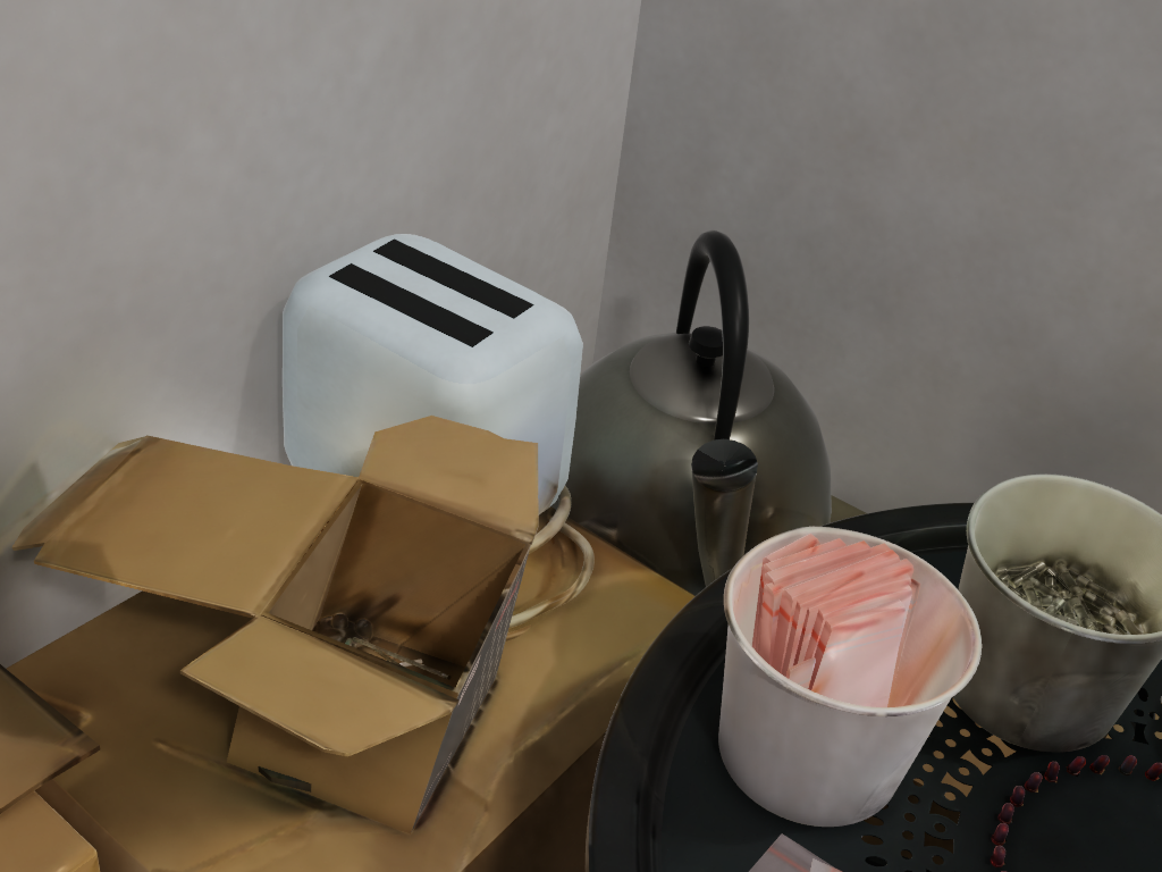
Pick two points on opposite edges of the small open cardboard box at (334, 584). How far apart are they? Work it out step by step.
Physical size ≈ 24.4 cm
Edge pixels: (74, 482), (502, 650)
Size in pixels = sqrt((502 - 74)^2 + (650 - 482)^2) = 460 px
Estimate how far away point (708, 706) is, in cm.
66.0
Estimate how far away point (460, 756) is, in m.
0.768
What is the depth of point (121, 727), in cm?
75.9
